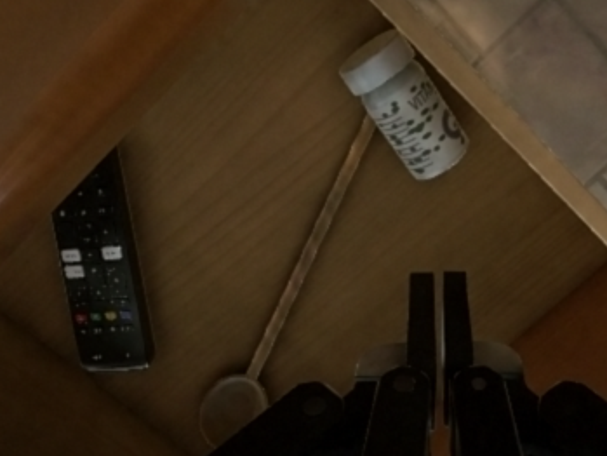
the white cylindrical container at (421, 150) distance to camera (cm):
29.3
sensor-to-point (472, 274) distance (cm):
35.8
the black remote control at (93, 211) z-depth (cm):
36.5
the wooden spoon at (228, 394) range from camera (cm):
42.1
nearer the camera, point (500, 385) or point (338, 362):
point (500, 385)
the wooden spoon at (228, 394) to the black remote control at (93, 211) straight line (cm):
15.5
